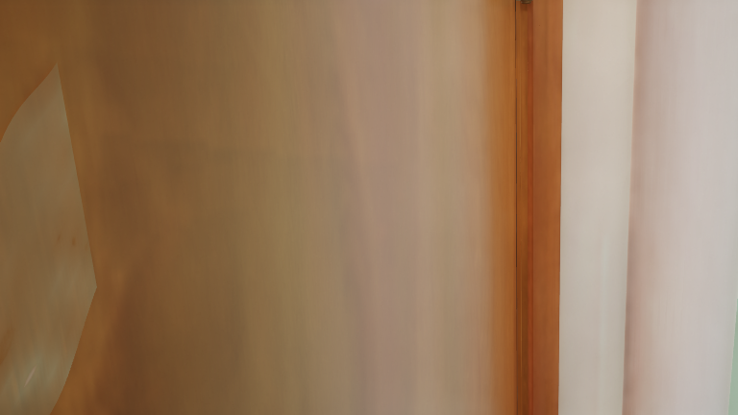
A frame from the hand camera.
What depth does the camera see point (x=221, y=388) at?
Its depth is about 9.4 inches.

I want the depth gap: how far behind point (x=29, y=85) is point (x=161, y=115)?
Point (x=161, y=115) is farther by 1.8 inches.

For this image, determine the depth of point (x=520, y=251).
It's roughly 39.6 inches from the lens.

